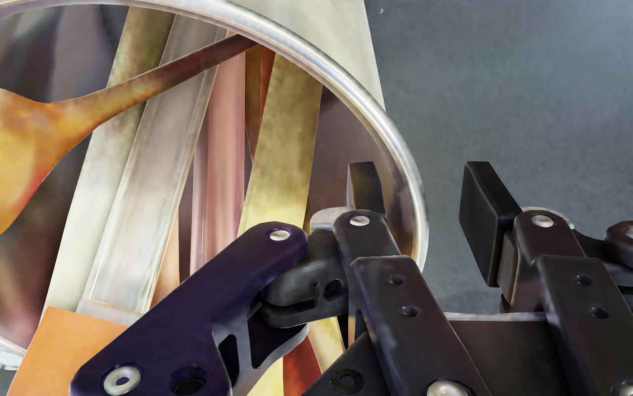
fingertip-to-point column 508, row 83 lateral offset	right: 2.7 inches
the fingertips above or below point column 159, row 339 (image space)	above
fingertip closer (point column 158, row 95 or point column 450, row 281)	point column 158, row 95
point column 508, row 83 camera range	11.3 inches
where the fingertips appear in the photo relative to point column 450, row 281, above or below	above
